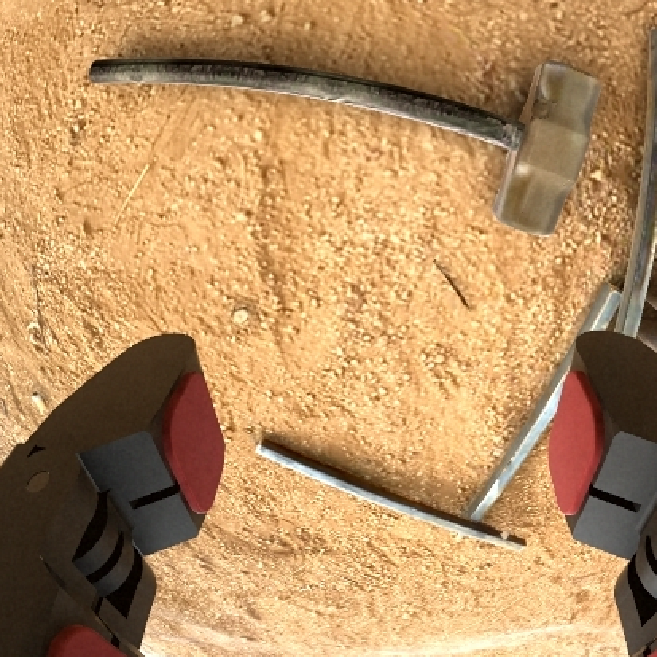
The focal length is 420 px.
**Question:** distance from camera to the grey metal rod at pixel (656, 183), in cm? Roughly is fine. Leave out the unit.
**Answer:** 17

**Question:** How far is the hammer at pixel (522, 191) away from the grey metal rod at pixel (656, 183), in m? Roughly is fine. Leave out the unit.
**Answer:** 0.09

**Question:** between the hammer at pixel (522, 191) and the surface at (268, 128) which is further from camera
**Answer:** surface at (268, 128)

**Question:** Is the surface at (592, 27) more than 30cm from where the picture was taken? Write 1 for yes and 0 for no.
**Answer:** 0

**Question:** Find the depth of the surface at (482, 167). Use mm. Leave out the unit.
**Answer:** 209

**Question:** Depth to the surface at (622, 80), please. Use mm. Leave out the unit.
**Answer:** 167

